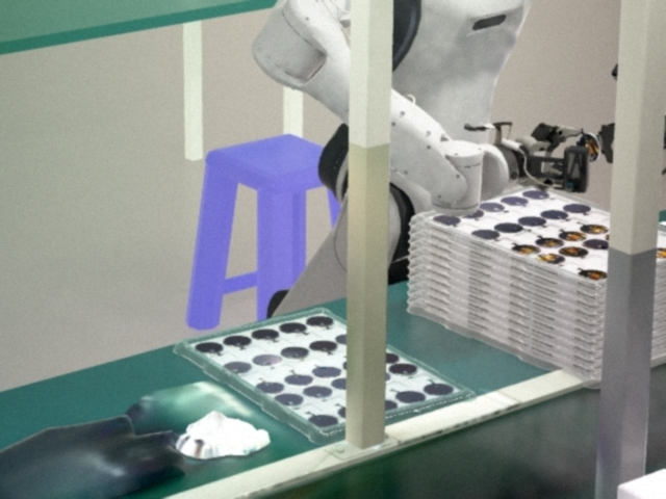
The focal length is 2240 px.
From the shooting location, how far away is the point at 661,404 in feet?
10.769

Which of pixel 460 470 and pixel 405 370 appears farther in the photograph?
pixel 405 370

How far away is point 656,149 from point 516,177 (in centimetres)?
83.3

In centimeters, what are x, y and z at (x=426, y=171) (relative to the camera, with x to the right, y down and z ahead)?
(13.7, -11.6, 329.7)

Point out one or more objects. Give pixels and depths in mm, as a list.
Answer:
- crumpled white cloth (235, 434): 3126 mm

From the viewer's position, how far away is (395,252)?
12.714 ft

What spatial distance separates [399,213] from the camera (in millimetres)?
3839

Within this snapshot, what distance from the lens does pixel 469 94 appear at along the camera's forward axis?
3751 mm

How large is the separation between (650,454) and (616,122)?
2.388 feet

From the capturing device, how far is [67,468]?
3021 mm

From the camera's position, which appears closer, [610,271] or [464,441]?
[610,271]

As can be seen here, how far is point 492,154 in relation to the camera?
3.355 m

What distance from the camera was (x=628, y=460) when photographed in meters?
2.667

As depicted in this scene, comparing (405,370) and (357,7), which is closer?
(357,7)

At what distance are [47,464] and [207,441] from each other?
225 mm

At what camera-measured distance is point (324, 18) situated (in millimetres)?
3297

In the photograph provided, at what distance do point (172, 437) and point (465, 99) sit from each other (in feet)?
3.011

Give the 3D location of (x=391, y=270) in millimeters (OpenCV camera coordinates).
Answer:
(110, 40, 4180)
